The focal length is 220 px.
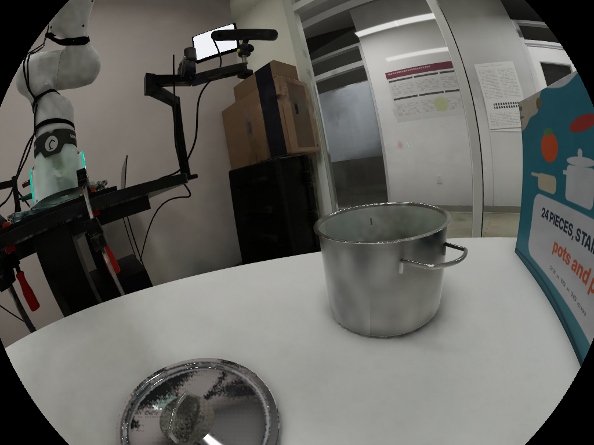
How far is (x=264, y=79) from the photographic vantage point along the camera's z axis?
1263mm

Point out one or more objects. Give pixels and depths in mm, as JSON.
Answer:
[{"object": "silver pot", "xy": [365, 295], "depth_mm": 116}, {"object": "carton", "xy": [282, 69], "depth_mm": 1227}]

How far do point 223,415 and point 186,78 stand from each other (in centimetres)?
61.3

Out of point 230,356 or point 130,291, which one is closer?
point 230,356

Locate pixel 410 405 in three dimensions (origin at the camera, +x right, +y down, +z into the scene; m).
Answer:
(0.054, 0.087, 0.068)

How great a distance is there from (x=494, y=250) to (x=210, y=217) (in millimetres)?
1808

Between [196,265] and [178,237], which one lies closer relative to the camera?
[178,237]

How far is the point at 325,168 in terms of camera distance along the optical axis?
1597 mm

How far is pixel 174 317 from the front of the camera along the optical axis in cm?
17.5

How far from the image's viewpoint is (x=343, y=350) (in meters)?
0.117

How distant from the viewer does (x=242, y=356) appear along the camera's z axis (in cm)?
12.4

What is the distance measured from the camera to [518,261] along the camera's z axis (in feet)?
0.454

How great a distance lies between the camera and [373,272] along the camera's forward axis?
109mm

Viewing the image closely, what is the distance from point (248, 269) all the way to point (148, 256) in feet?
4.782

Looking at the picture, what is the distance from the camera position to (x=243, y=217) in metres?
1.583

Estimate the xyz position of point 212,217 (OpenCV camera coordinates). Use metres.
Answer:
(-0.701, -0.041, 1.734)

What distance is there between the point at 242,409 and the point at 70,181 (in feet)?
1.680

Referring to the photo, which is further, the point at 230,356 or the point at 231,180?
the point at 231,180
